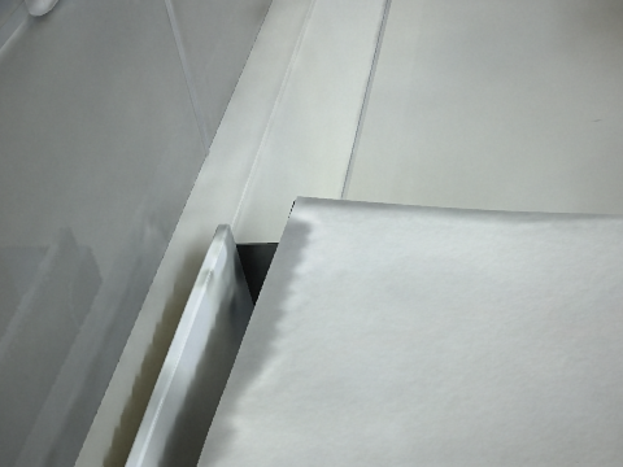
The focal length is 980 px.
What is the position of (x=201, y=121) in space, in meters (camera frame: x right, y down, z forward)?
(-0.039, -0.040, 0.352)

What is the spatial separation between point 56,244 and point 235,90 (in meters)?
0.163

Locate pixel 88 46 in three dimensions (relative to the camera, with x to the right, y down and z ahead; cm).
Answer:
(-6.0, -5.0, 26.5)

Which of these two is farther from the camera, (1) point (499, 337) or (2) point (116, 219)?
(2) point (116, 219)

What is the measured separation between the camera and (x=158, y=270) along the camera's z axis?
0.312 meters

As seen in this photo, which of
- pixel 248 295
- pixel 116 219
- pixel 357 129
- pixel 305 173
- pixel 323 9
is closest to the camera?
pixel 116 219

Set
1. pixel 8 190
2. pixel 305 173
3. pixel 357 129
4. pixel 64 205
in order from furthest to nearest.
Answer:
pixel 357 129
pixel 305 173
pixel 64 205
pixel 8 190

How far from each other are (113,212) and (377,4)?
38.2 centimetres

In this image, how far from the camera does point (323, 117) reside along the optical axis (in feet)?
1.514

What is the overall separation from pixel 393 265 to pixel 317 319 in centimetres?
2.7

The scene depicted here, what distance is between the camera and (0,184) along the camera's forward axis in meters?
0.221

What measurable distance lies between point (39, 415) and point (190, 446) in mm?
42

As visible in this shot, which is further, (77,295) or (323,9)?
(323,9)

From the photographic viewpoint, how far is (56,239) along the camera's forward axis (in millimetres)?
245

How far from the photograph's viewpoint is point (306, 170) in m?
0.426

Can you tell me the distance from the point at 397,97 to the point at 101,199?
321 millimetres

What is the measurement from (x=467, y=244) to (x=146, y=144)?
106 mm

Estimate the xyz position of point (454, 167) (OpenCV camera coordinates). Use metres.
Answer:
(0.074, -0.034, 0.504)

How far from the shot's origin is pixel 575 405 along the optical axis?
8.40 inches

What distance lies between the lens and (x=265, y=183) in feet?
1.186

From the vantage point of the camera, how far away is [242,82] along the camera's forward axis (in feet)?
1.305

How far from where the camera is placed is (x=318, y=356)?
9.19 inches

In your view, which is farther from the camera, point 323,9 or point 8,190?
point 323,9
